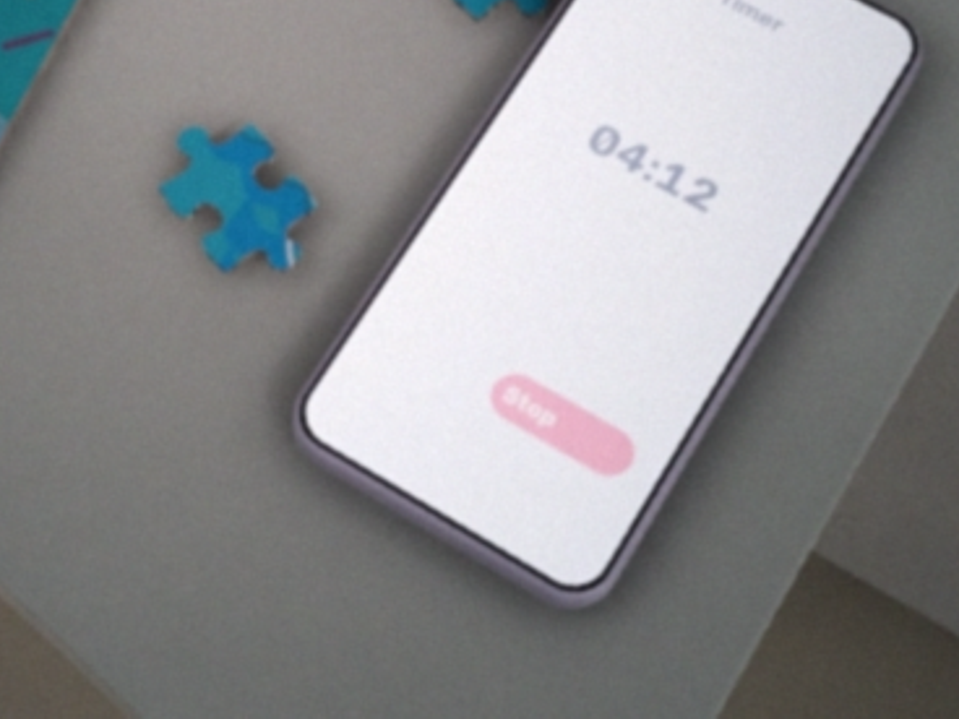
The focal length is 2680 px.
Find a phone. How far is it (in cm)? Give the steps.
Pixel: (642, 293)
Endpoints: (461, 151), (763, 332)
Apparent span = sqrt((763 - 461)**2 + (332 - 151)**2) = 352 px
Actual span ~ 8.1 cm
Distance from the camera = focal length * actual span / apparent span = 2680 * 8.1 / 352 = 61.7 cm
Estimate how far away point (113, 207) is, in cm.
63.7
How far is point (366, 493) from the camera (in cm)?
60.0
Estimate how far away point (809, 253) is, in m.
0.622
